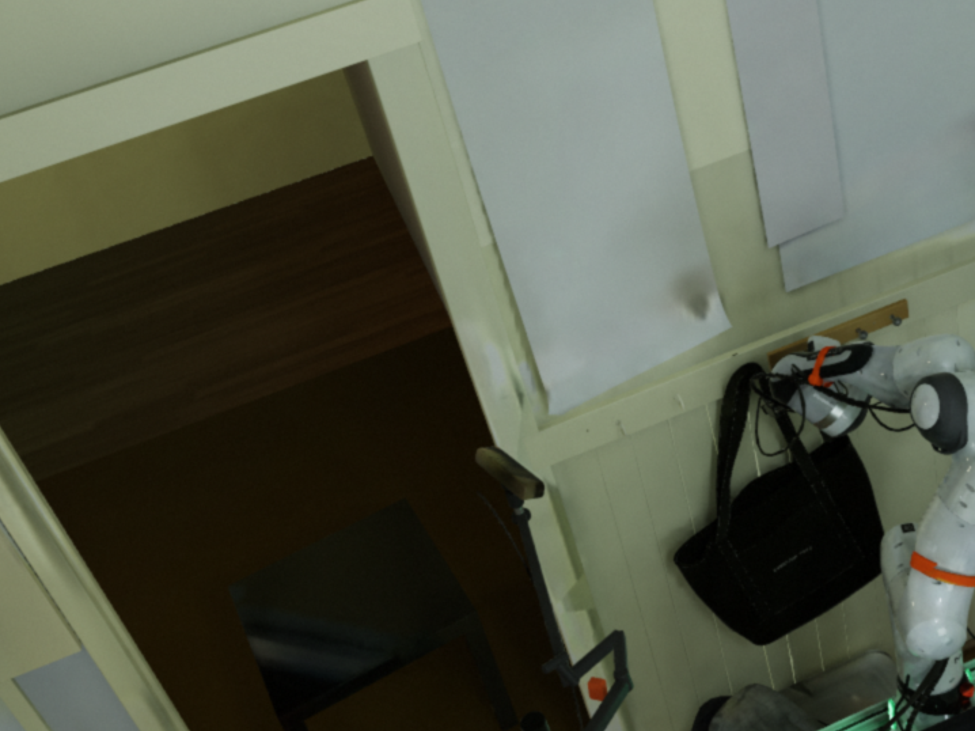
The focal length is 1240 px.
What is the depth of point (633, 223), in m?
2.26
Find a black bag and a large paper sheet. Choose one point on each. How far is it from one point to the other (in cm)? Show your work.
Black bag: pixel (799, 514), depth ≈ 267.9 cm
Large paper sheet: pixel (526, 53), depth ≈ 206.7 cm
Gap in the image plane ≈ 102.6 cm
Depth gap = 267.9 - 206.7 = 61.2 cm
Distance = √(gap in the image plane² + depth gap²) = √(102.6² + 61.2²) = 119.5 cm
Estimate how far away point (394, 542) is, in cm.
338.7
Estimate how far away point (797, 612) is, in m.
2.75
